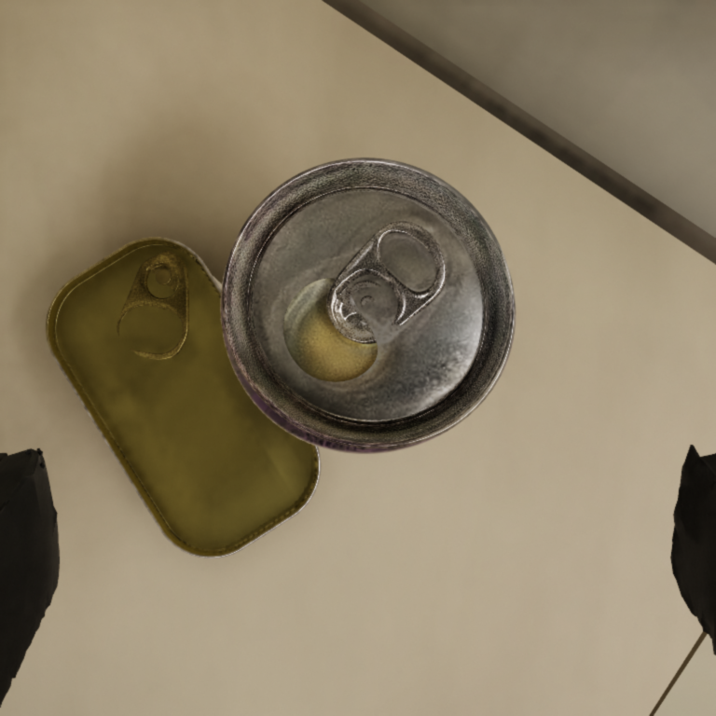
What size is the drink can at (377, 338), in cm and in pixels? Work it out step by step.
True size ≈ 5.5 cm
Endpoints: (319, 165), (413, 446)
Apparent size = √((413 - 319)² + (446 - 165)²) = 296 px
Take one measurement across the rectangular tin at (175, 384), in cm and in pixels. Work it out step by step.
True size ≈ 10.2 cm
Endpoints: (100, 260), (267, 533)
Apparent size = √((267 - 100)² + (533 - 260)²) = 320 px
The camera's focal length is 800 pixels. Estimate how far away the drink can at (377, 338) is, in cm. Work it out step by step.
Depth = focal length × true size / apparent size = 800 × 5.5 / 296 = 14.9 cm
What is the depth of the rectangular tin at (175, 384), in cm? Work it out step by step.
Depth = focal length × true size / apparent size = 800 × 10.2 / 320 = 25.5 cm
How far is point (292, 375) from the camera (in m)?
0.150
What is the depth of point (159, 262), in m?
0.256
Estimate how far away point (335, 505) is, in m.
0.300
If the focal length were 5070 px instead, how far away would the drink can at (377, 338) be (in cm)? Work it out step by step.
Depth = focal length × true size / apparent size = 5070 × 5.5 / 296 = 94.2 cm
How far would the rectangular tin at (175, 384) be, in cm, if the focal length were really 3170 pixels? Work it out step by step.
Depth = focal length × true size / apparent size = 3170 × 10.2 / 320 = 101.0 cm
